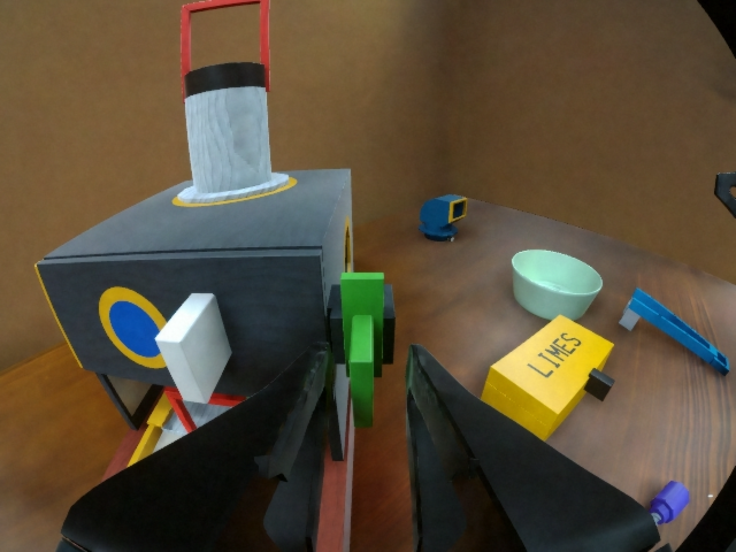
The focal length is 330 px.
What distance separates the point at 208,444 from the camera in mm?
39

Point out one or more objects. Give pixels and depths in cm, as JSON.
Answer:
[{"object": "green bowl", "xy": [561, 281], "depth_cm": 39.4}, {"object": "thumbscrew", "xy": [665, 495], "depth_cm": 11.4}, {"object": "white cylinder", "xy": [243, 132], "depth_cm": 15.1}, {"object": "blue hood", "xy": [442, 211], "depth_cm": 52.1}, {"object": "yellow box", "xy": [543, 368], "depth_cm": 21.7}]

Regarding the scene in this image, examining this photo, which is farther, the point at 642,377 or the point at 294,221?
the point at 642,377

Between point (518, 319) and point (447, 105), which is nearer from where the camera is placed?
point (518, 319)

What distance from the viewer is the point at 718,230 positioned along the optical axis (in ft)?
1.32

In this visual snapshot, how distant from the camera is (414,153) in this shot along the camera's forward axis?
0.69 meters

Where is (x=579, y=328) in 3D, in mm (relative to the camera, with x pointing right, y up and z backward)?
(197, -49, -258)

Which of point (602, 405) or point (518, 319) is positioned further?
point (518, 319)

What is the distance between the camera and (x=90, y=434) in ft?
0.61

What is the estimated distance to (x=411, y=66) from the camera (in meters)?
0.59

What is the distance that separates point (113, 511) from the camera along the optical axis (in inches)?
0.85

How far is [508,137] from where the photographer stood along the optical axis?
27.79 inches

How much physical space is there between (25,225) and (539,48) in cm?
98.2

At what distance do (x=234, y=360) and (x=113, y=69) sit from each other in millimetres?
389

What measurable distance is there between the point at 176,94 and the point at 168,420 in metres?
0.37

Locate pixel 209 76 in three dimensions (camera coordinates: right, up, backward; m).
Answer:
(-0.080, 0.101, -0.130)

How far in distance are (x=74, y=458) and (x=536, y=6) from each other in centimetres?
107.1

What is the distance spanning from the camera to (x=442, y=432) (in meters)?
0.05
